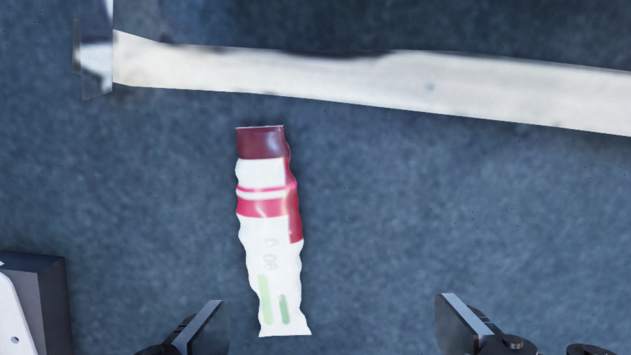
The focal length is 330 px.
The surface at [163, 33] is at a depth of 21.2 cm.
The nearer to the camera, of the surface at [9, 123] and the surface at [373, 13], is the surface at [373, 13].
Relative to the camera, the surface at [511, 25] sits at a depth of 19.7 cm.
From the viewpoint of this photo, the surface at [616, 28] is 19.4 cm away.
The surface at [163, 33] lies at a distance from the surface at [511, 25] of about 21.3 cm.
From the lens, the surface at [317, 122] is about 21.9 cm away.
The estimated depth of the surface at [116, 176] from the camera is 23.7 cm.
